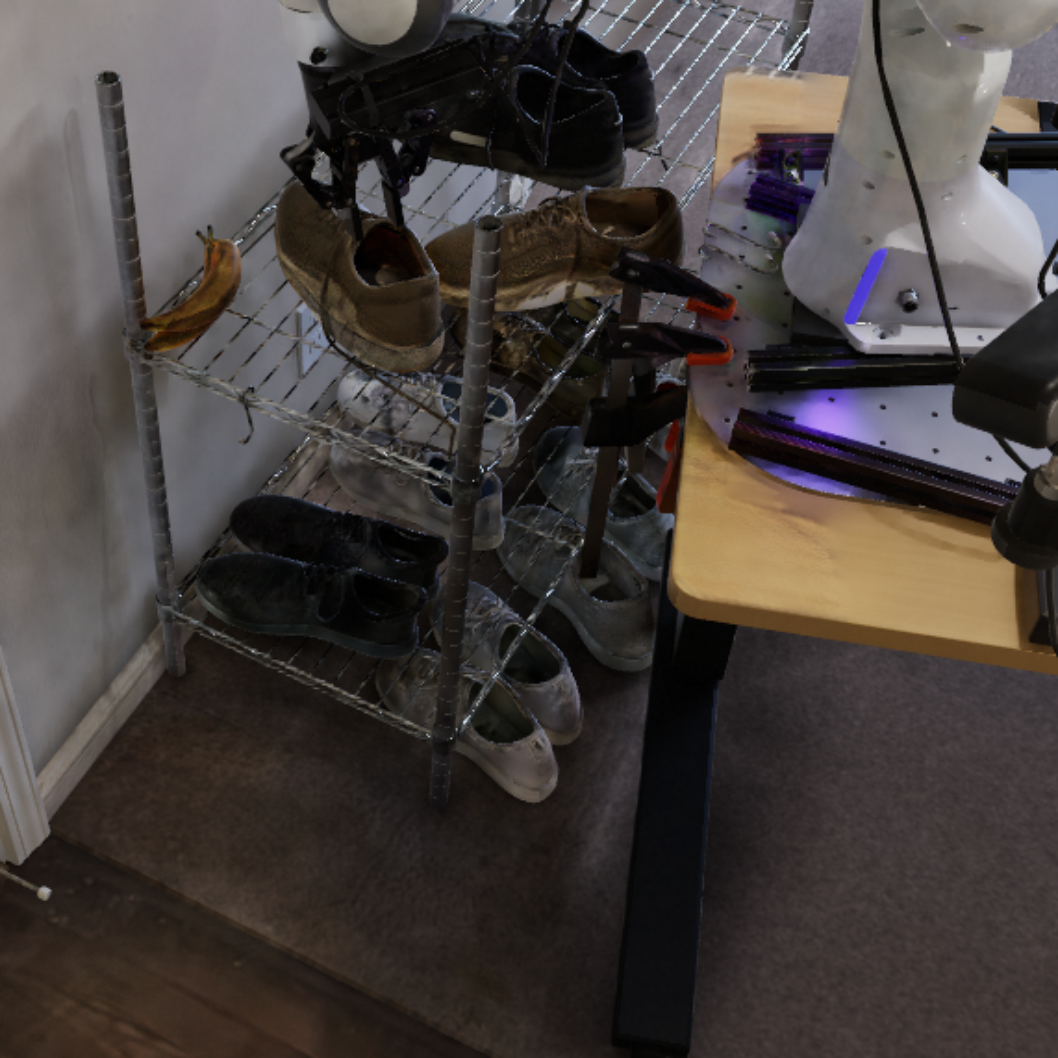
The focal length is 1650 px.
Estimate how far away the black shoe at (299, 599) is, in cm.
201.7
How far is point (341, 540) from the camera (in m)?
1.96
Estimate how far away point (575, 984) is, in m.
1.82
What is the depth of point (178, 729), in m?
2.04
